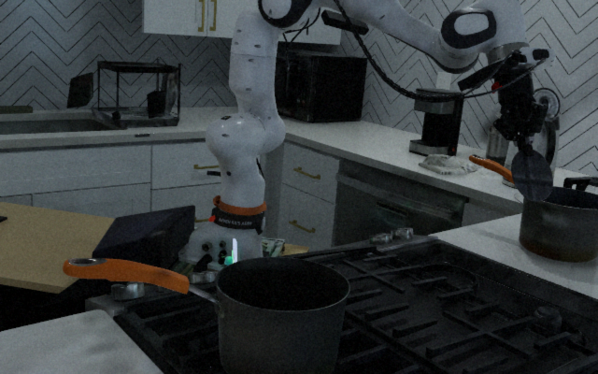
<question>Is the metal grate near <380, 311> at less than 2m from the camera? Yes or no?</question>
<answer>Yes.</answer>
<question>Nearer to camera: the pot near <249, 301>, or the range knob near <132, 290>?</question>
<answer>The pot.</answer>
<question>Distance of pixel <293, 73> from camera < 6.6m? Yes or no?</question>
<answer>Yes.</answer>
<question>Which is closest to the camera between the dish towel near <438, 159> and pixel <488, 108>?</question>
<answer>The dish towel near <438, 159>.</answer>
